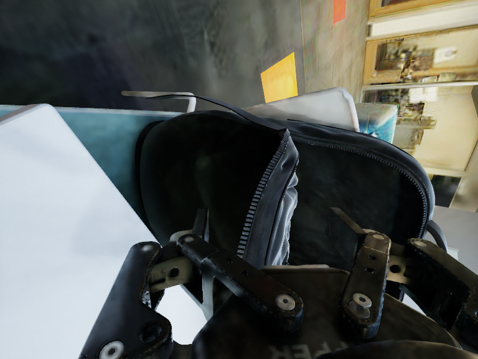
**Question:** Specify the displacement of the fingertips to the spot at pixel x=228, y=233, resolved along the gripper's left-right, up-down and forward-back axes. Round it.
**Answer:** left by 0.02 metres; down by 0.11 metres; forward by 0.16 metres

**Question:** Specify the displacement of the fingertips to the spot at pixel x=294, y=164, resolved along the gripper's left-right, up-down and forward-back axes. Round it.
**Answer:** right by 0.04 metres; up by 0.02 metres; forward by 0.06 metres

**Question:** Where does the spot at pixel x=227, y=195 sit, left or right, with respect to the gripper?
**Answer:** left

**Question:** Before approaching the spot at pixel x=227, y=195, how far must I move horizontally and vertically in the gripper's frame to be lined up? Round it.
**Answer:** left by 0.03 metres; down by 0.05 metres

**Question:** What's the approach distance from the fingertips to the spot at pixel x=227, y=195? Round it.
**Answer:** 0.16 metres

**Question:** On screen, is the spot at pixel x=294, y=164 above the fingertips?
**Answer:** yes

